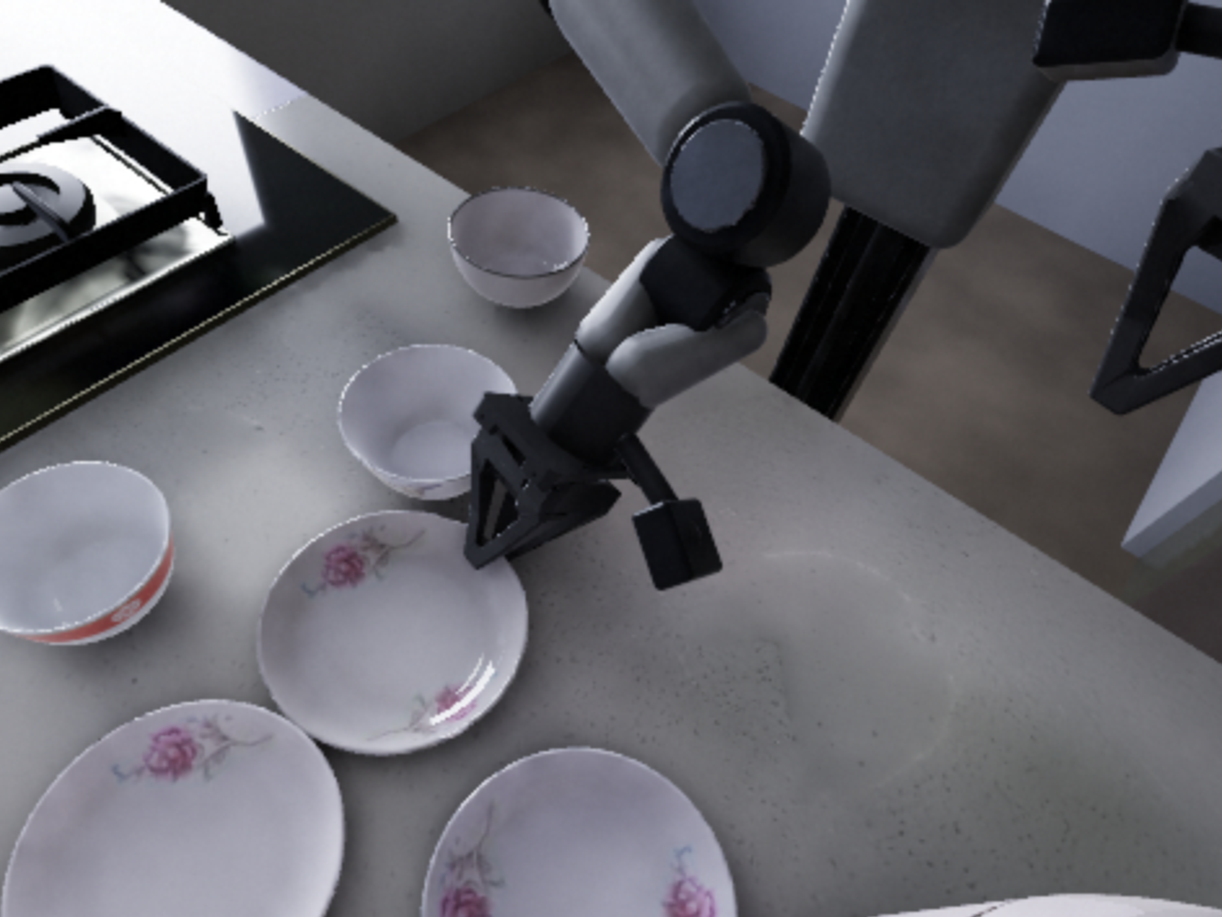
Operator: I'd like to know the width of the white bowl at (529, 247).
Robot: 11.2 centimeters
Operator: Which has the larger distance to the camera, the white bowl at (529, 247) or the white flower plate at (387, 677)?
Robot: the white bowl
